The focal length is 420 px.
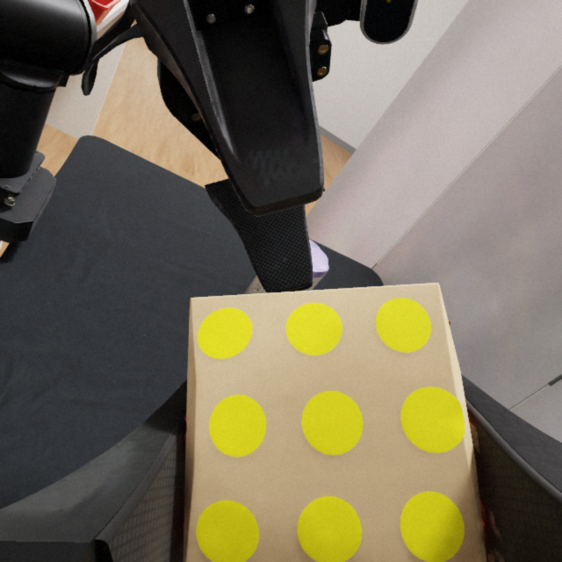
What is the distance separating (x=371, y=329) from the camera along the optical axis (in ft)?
0.29

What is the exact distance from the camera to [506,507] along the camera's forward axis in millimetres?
73

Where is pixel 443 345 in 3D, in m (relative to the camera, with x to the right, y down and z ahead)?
(0.034, 0.013, 0.087)

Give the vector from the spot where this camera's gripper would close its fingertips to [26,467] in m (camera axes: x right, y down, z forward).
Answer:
(-0.178, 0.091, 0.153)

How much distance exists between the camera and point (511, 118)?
72.2 centimetres

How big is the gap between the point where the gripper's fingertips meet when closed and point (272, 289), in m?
0.07

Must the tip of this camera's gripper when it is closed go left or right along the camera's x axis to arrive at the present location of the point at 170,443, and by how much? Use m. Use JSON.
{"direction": "left", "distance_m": 0.032}

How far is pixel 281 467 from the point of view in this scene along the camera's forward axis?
8.1 cm

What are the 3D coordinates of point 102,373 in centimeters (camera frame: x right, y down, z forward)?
(-15.2, 7.9, 35.4)

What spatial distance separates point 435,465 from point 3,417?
310 millimetres

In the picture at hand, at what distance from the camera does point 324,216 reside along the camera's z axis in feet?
3.84

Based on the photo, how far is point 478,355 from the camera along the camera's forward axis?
617 mm

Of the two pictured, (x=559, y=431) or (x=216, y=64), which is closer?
(x=216, y=64)

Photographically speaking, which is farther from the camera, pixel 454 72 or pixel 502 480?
pixel 454 72

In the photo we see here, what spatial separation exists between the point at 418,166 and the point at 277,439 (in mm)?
906

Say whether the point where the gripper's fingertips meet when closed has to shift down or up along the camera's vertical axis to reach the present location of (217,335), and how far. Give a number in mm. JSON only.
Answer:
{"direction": "up", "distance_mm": 20}

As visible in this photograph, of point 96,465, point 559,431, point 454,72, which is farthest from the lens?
point 454,72

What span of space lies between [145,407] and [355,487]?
1.022ft

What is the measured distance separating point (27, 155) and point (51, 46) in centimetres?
9.6

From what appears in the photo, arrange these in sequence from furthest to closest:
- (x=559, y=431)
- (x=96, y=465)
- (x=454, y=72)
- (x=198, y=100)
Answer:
(x=454, y=72), (x=559, y=431), (x=198, y=100), (x=96, y=465)

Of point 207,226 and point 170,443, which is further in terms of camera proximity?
point 207,226

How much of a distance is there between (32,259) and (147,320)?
121 mm

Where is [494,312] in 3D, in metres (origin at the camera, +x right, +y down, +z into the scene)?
(0.316, 0.046, 0.618)

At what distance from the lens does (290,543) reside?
0.255ft

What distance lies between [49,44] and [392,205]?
0.74 m

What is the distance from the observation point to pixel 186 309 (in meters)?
0.47

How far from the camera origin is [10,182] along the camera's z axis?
359mm
